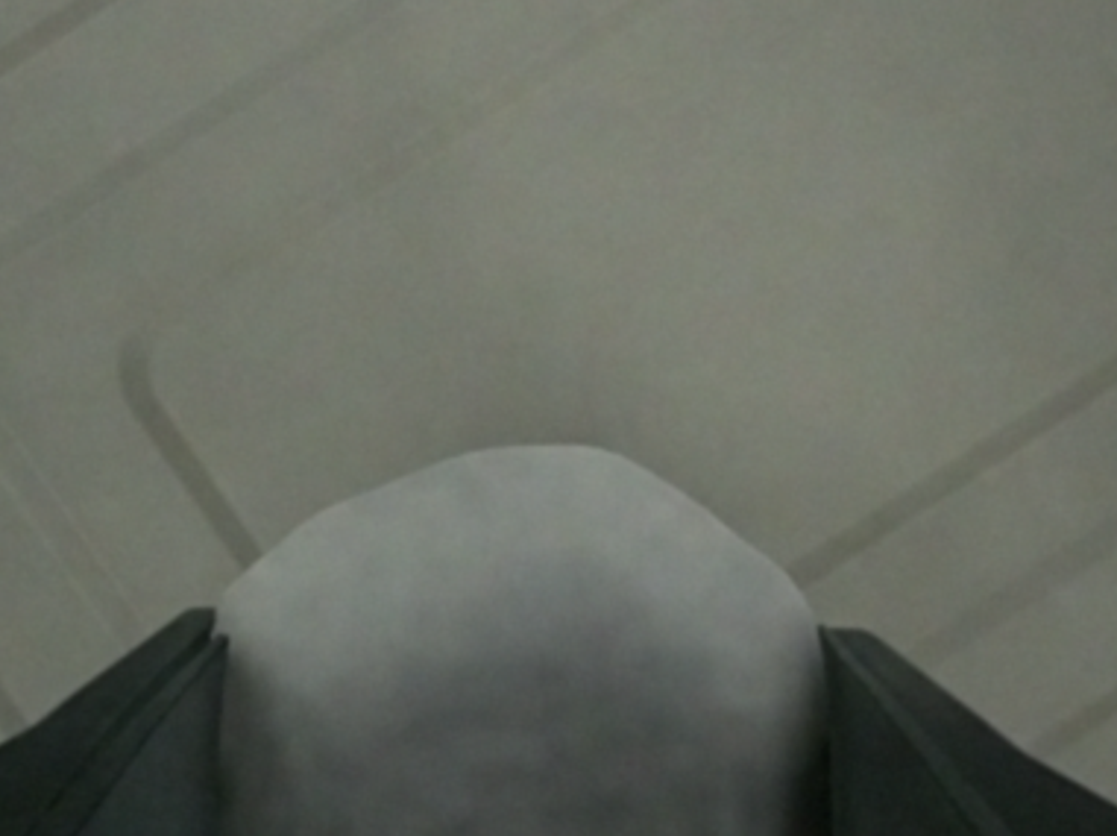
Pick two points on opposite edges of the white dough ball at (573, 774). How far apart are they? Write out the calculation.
Real size ≈ 5.2 cm
Edges: (217, 783), (829, 769)
Size in pixels = √((829 − 217)² + (783 − 769)²) = 612 px
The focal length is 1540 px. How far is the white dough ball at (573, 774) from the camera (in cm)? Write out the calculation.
Distance = focal length × real size ÷ size in pixels = 1540 × 5.2 ÷ 612 = 13.1 cm
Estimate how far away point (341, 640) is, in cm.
12.9
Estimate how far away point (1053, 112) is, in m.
0.231
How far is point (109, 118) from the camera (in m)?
0.227
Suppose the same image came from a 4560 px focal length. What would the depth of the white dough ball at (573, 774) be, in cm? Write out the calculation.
Distance = focal length × real size ÷ size in pixels = 4560 × 5.2 ÷ 612 = 38.7 cm
